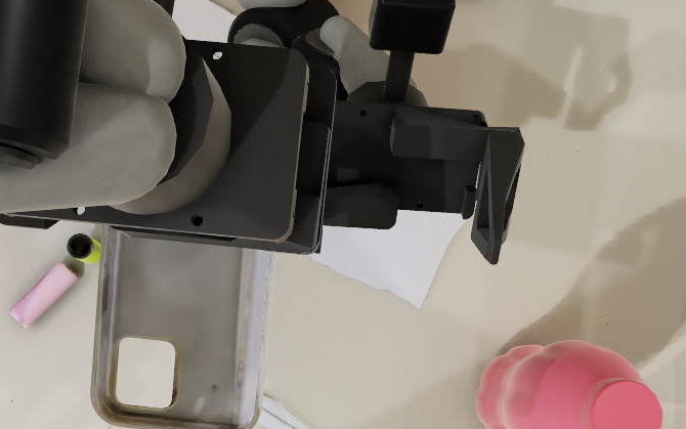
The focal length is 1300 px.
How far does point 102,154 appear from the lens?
0.36m

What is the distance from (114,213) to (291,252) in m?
0.06

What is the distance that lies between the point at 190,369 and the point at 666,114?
20.57 inches

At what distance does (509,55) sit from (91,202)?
2.058ft

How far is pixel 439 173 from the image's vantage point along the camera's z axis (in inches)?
29.63

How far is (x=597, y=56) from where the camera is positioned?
3.136 feet

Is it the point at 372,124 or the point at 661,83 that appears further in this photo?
the point at 661,83

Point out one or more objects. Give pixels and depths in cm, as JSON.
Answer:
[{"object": "pink cylinder", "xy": [38, 292], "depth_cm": 90.8}, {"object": "lime green cylinder", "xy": [93, 257], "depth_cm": 90.2}, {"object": "grey phone case", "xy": [164, 285], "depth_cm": 54.5}]

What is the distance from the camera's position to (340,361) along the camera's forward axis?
92.5 cm

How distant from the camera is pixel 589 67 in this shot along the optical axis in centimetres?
95.5

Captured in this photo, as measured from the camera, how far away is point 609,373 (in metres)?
0.67

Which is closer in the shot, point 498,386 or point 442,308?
point 498,386

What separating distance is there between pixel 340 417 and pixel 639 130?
30.1 cm

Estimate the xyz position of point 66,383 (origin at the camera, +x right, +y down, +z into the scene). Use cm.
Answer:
(-19.6, 12.0, 91.9)

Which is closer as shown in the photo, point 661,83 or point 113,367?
point 113,367

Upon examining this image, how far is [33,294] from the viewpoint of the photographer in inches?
35.75

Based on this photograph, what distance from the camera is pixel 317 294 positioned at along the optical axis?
36.64 inches

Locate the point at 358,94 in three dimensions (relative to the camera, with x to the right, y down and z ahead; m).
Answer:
(0.009, -0.071, 0.770)
